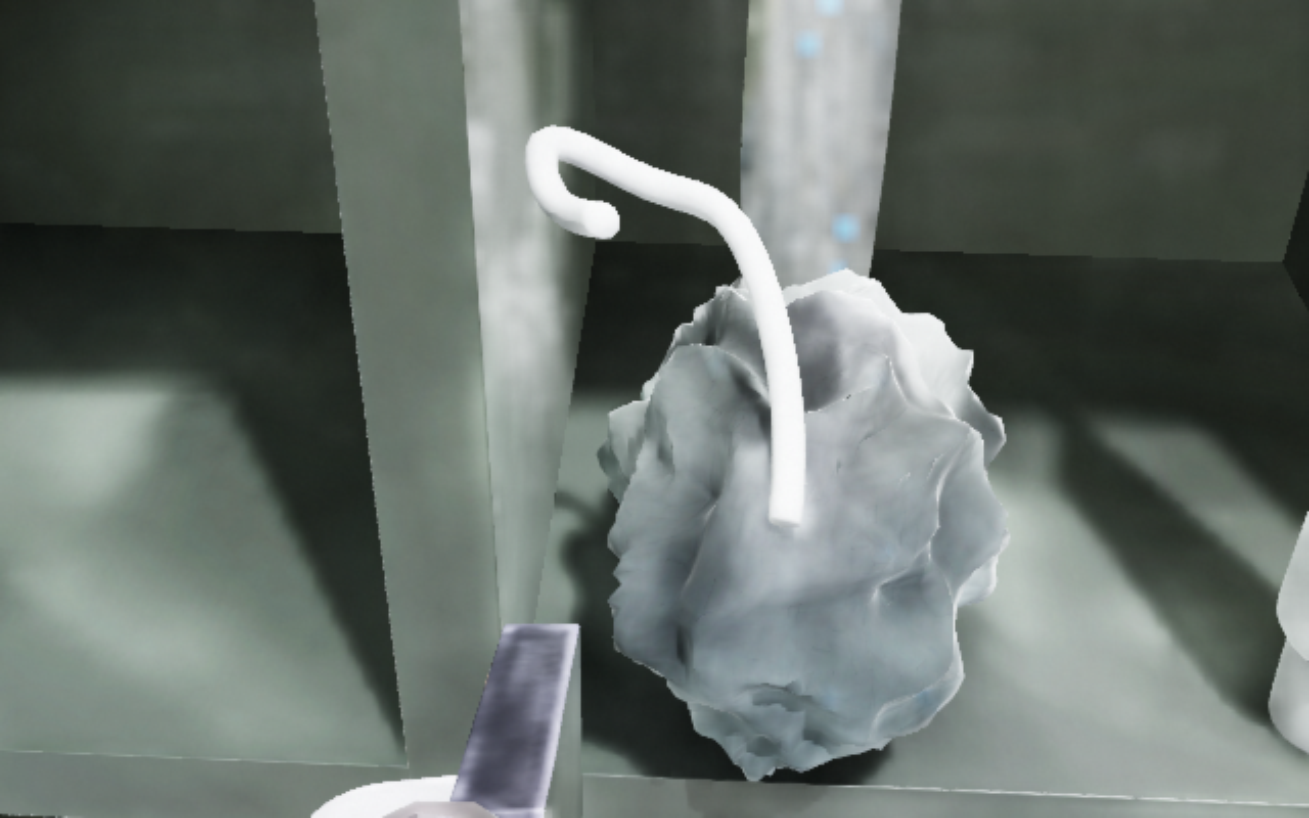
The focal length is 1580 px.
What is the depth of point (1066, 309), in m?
0.42
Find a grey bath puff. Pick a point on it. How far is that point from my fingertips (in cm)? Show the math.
Where the fingertips would meet: pixel (985, 666), depth ≈ 16.7 cm
Grey bath puff: pixel (798, 422), depth ≈ 24.4 cm
Ahead = object depth - fingertip depth = 24.4 - 16.7 = 7.7 cm
Right of the fingertips ≈ -1.3 cm
Down from the fingertips ≈ -2.5 cm
Total distance = sqrt(ahead^2 + right^2 + down^2) = sqrt(7.7^2 + (-1.3)^2 + (-2.5)^2) = 8.2 cm
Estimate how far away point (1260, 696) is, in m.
0.31
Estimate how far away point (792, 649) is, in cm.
24.8
